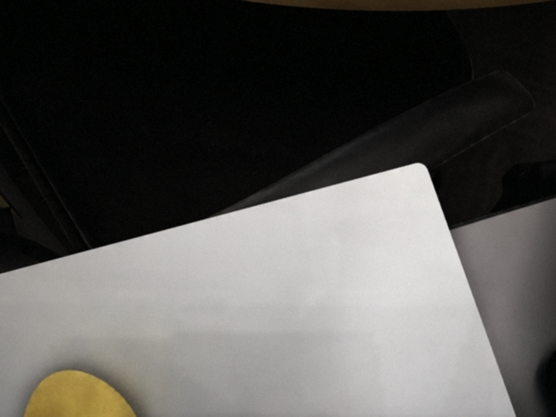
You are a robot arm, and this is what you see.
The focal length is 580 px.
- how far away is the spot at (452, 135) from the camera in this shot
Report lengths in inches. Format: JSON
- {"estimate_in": 13.2}
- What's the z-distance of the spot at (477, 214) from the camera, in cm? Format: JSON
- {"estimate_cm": 94.7}
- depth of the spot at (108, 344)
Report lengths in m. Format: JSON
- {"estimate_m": 0.166}
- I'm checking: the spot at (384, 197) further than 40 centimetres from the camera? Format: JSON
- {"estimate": false}
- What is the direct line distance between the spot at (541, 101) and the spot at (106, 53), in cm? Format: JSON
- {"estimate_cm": 77.0}
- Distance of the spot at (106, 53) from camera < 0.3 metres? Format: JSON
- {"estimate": false}
